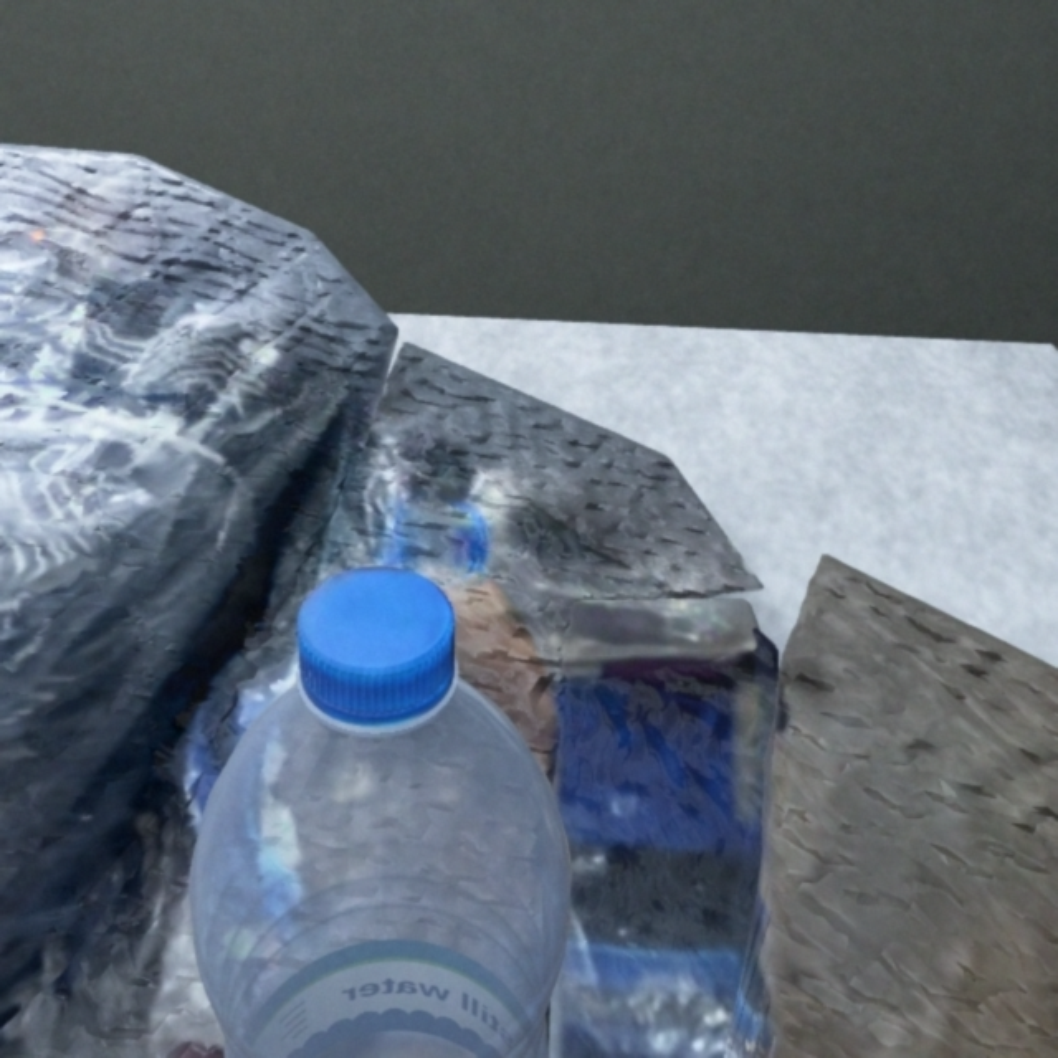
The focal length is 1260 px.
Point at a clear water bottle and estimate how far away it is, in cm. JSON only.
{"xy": [346, 905], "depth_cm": 25.3}
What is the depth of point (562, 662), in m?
0.577
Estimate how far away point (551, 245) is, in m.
1.413
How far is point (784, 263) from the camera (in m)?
1.426
